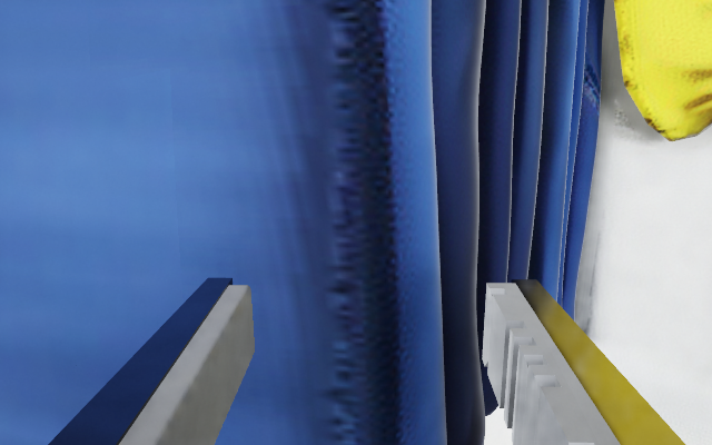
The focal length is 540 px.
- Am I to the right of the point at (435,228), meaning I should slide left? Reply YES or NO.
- NO
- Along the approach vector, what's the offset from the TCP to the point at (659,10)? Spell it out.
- One hundred fifty-seven millimetres
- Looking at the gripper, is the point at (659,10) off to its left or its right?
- Right
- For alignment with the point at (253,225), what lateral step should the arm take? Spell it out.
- Left: twenty-four millimetres
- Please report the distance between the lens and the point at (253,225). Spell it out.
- One hundred eight millimetres
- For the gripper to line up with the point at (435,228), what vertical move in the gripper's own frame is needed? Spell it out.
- Up: two millimetres
